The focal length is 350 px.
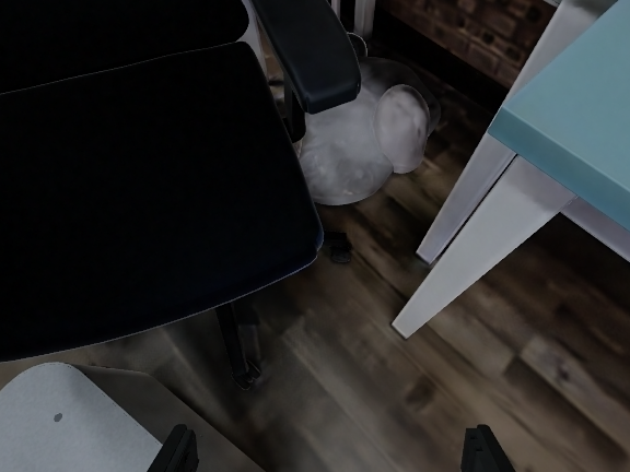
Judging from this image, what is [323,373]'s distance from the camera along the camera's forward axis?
876 mm

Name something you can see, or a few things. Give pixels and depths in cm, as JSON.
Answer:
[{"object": "black office chair", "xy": [102, 172], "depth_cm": 57.8}]

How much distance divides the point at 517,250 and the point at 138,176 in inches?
37.68

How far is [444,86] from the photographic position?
124.2 cm

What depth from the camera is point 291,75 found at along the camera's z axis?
37.7 centimetres

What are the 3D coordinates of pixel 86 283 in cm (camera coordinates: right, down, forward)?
(-30.8, 6.4, 50.2)

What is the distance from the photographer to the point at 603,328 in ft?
2.886

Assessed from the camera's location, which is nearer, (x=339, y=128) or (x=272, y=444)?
(x=272, y=444)

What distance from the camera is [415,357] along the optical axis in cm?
87.8

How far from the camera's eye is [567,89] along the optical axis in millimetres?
222

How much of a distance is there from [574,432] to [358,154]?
89.1cm

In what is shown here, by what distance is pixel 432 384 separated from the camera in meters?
0.851

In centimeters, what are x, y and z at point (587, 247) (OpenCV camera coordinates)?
(78.6, 3.2, 97.1)

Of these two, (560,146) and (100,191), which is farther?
(100,191)

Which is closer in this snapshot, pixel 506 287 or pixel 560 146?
pixel 560 146

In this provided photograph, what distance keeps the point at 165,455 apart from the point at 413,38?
142.0 cm

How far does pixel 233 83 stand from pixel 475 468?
2.150 ft

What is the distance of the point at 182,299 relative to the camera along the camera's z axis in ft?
1.635
